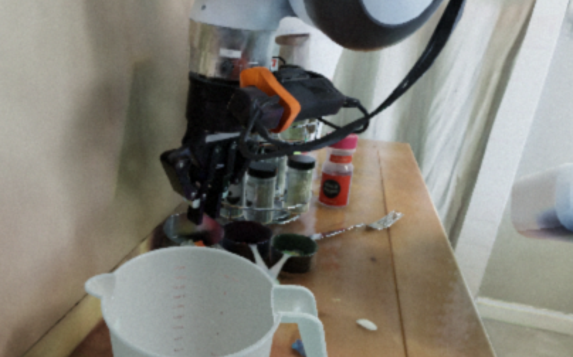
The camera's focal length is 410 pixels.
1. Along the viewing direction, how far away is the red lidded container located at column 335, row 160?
Somewhere near 0.754 meters.
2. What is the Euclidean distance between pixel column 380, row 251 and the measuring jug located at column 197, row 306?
About 0.349 meters apart.
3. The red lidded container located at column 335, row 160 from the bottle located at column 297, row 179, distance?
~0.104 meters
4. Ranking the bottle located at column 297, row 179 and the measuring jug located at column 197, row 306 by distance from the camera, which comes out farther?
the bottle
